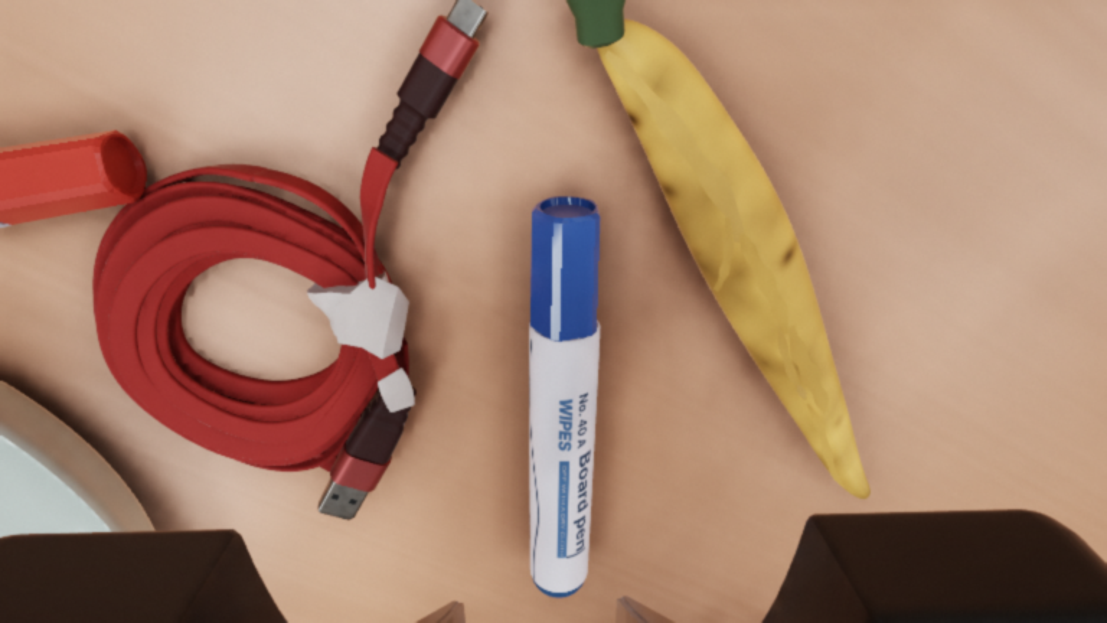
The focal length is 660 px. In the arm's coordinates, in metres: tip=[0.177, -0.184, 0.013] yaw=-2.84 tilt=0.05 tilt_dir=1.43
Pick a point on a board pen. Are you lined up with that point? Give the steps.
Board pen: pixel (558, 535)
Where the gripper would land: (542, 492)
Gap right in the image ≈ 0.004 m
Gap up in the image ≈ -0.016 m
Image right, in the arm's axes = (cos(yaw), sin(yaw)) = (cos(-2.84), sin(-2.84)) = (-0.955, -0.297)
Image up, in the arm's axes = (-sin(yaw), cos(yaw)) = (0.297, -0.955)
Move = gap right · image right + gap up · image up = 0.004 · (-0.955, -0.297) + (-0.016) · (0.297, -0.955) = (-0.009, 0.014) m
Target = tip + move = (0.177, -0.184) + (-0.009, 0.014) = (0.168, -0.170) m
Length of the move = √((-0.009)² + 0.014²) = 0.017 m
Lined up (within 0.02 m)? 0.017 < 0.02, so yes
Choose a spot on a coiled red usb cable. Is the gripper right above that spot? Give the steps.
Coiled red usb cable: pixel (254, 408)
Where the gripper would land: (542, 492)
Gap right in the image ≈ -0.079 m
Gap up in the image ≈ 0.022 m
Image right, in the arm's axes = (cos(yaw), sin(yaw)) = (cos(-2.84), sin(-2.84)) = (-0.955, -0.297)
Image up, in the arm's axes = (-sin(yaw), cos(yaw)) = (0.297, -0.955)
Move = gap right · image right + gap up · image up = -0.079 · (-0.955, -0.297) + 0.022 · (0.297, -0.955) = (0.082, 0.002) m
Target = tip + move = (0.177, -0.184) + (0.082, 0.002) = (0.259, -0.182) m
Length of the move = √(0.082² + 0.002²) = 0.082 m
Lined up (within 0.02 m)? 0.082 ≥ 0.02, so no
